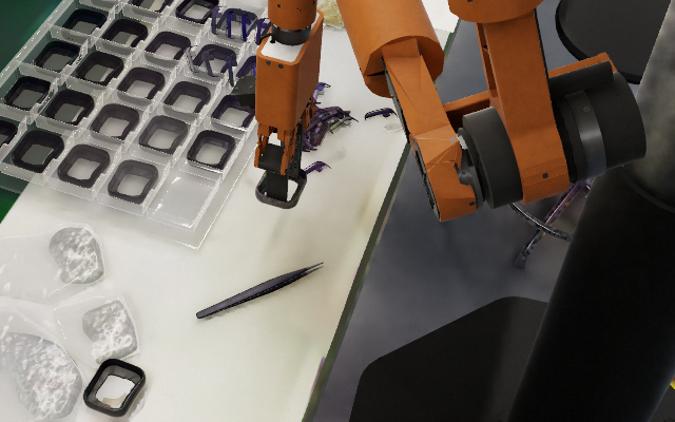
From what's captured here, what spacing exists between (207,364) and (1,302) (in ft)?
0.712

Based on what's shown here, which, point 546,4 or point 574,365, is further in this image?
point 546,4

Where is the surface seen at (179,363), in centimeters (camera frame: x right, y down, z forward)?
(-15.1, 14.6, 105.2)

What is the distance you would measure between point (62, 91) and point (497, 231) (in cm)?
119.3

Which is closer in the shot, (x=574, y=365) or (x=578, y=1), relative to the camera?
(x=574, y=365)

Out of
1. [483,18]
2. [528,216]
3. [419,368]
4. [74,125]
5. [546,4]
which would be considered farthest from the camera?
[546,4]

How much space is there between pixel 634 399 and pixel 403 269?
1011mm

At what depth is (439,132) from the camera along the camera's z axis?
27.61 inches

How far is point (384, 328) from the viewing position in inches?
81.44

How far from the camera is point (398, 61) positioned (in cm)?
75.1

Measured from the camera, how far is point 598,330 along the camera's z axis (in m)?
1.114

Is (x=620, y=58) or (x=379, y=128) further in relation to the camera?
(x=620, y=58)

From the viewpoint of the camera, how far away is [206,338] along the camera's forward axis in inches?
42.27

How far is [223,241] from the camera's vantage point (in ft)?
3.800

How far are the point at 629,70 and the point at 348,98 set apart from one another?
2.463ft

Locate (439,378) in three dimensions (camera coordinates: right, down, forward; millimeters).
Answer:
(142, 233, 1527)

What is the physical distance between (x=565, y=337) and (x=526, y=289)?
3.300 ft

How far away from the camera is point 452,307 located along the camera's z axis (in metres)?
2.115

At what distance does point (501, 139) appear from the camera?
0.678 metres

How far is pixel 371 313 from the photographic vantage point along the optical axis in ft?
6.855

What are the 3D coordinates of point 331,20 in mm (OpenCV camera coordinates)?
(-7, -245, 1411)

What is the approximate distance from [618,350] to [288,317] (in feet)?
1.111

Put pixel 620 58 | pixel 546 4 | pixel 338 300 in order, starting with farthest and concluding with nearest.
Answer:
pixel 546 4 > pixel 620 58 > pixel 338 300
